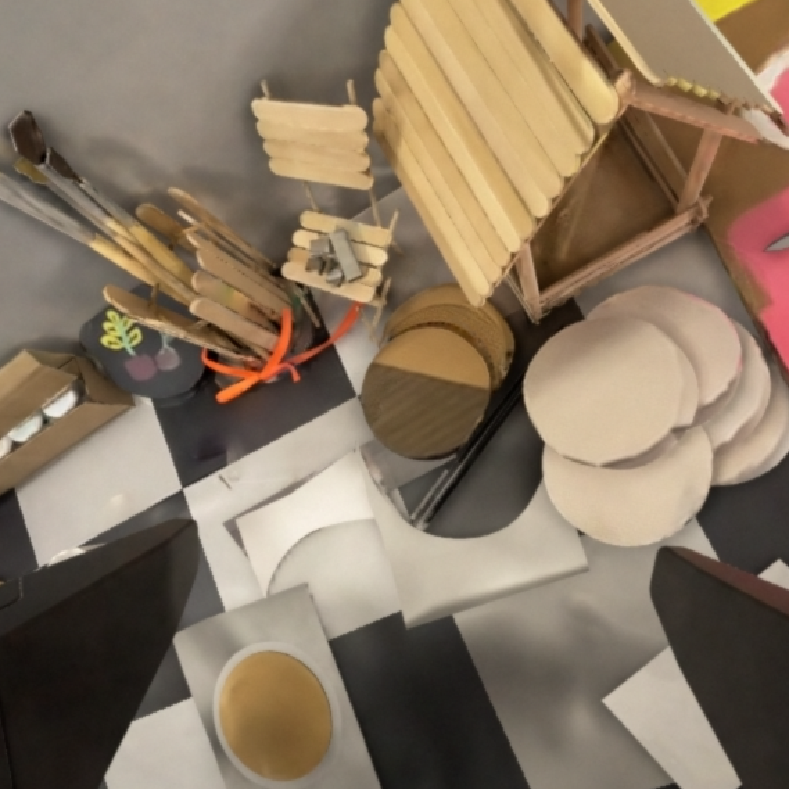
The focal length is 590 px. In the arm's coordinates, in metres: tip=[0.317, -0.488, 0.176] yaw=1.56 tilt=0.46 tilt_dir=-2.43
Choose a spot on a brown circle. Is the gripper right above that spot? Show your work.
Brown circle: at (434, 300)
Going straight down, the gripper lands at: (523, 497)
Gap right in the image ≈ -0.054 m
Gap up in the image ≈ 0.110 m
Image right, in the arm's axes = (cos(yaw), sin(yaw)) = (cos(1.56), sin(1.56)) = (0.011, 1.000)
Image up, in the arm's axes = (-sin(yaw), cos(yaw)) = (-1.000, 0.011)
Move = gap right · image right + gap up · image up = -0.054 · (0.011, 1.000) + 0.110 · (-1.000, 0.011) = (-0.111, -0.053) m
Target = tip + move = (0.317, -0.488) + (-0.111, -0.053) = (0.206, -0.541) m
Distance to move = √((-0.111)² + (-0.053)²) = 0.123 m
Lined up (within 0.02 m)? 0.123 ≥ 0.02, so no
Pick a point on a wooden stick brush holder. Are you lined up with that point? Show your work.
Wooden stick brush holder: at (287, 327)
Going straight down, the gripper lands at: (523, 497)
Gap right in the image ≈ -0.143 m
Gap up in the image ≈ 0.093 m
Image right, in the arm's axes = (cos(yaw), sin(yaw)) = (cos(1.56), sin(1.56)) = (0.011, 1.000)
Image up, in the arm's axes = (-sin(yaw), cos(yaw)) = (-1.000, 0.011)
Move = gap right · image right + gap up · image up = -0.143 · (0.011, 1.000) + 0.093 · (-1.000, 0.011) = (-0.095, -0.142) m
Target = tip + move = (0.317, -0.488) + (-0.095, -0.142) = (0.222, -0.630) m
Distance to move = √((-0.095)² + (-0.142)²) = 0.171 m
Lined up (within 0.02 m)? 0.171 ≥ 0.02, so no
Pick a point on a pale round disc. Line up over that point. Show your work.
Pale round disc: at (703, 348)
Going straight down, the gripper lands at: (523, 497)
Gap right in the image ≈ 0.082 m
Gap up in the image ≈ 0.080 m
Image right, in the arm's axes = (cos(yaw), sin(yaw)) = (cos(1.56), sin(1.56)) = (0.011, 1.000)
Image up, in the arm's axes = (-sin(yaw), cos(yaw)) = (-1.000, 0.011)
Move = gap right · image right + gap up · image up = 0.082 · (0.011, 1.000) + 0.080 · (-1.000, 0.011) = (-0.079, 0.083) m
Target = tip + move = (0.317, -0.488) + (-0.079, 0.083) = (0.238, -0.405) m
Distance to move = √((-0.079)² + 0.083²) = 0.115 m
Already lined up (within 0.02 m)? 0.115 ≥ 0.02, so no
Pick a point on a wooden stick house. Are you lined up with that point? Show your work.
Wooden stick house: at (501, 204)
Going straight down, the gripper lands at: (523, 497)
Gap right in the image ≈ -0.004 m
Gap up in the image ≈ 0.117 m
Image right, in the arm's axes = (cos(yaw), sin(yaw)) = (cos(1.56), sin(1.56)) = (0.011, 1.000)
Image up, in the arm's axes = (-sin(yaw), cos(yaw)) = (-1.000, 0.011)
Move = gap right · image right + gap up · image up = -0.004 · (0.011, 1.000) + 0.117 · (-1.000, 0.011) = (-0.117, -0.003) m
Target = tip + move = (0.317, -0.488) + (-0.117, -0.003) = (0.200, -0.491) m
Distance to move = √((-0.117)² + (-0.003)²) = 0.117 m
Lined up (within 0.02 m)? 0.117 ≥ 0.02, so no
